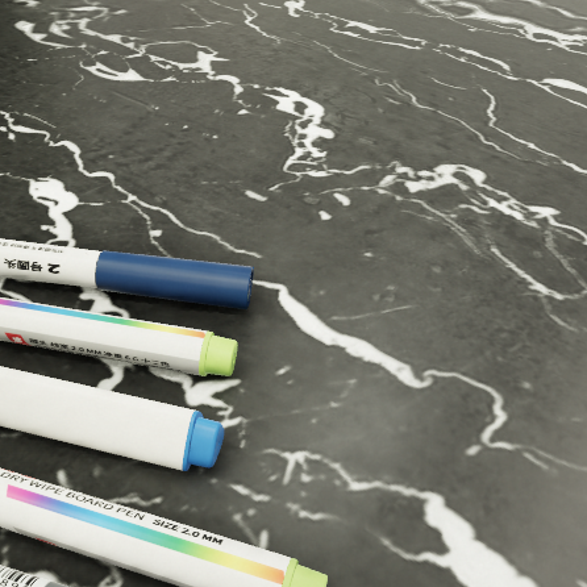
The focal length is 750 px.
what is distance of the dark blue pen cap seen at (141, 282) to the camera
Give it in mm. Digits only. 197
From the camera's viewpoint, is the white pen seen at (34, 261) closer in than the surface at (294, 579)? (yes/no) no
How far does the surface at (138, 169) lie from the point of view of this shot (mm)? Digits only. 252
